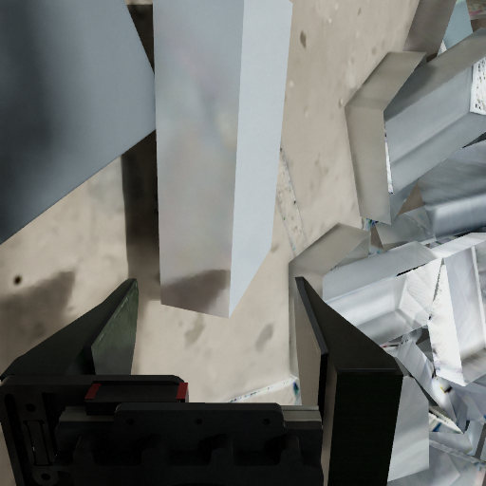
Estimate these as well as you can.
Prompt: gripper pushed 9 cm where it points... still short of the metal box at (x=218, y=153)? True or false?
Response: False

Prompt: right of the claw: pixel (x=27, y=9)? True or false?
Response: False

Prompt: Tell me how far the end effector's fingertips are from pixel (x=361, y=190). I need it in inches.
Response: Close to 17.6 in.

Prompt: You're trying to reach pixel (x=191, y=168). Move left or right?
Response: left

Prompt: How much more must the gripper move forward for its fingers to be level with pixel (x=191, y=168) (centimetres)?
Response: It's 5.4 cm.

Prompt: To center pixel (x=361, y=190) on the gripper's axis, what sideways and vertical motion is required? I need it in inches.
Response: In the gripper's own frame, pointing the fingers straight at pixel (x=361, y=190) calls for a shift of 7.3 in right and 1.3 in down.

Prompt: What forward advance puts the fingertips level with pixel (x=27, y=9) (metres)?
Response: 0.006 m forward.

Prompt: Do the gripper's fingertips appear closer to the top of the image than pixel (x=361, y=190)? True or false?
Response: False.

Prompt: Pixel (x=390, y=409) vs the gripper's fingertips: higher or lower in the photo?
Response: In the photo, pixel (x=390, y=409) appears lower than the gripper's fingertips.

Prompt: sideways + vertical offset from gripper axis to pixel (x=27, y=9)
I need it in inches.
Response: Move the gripper 3.1 in left and 5.3 in up.

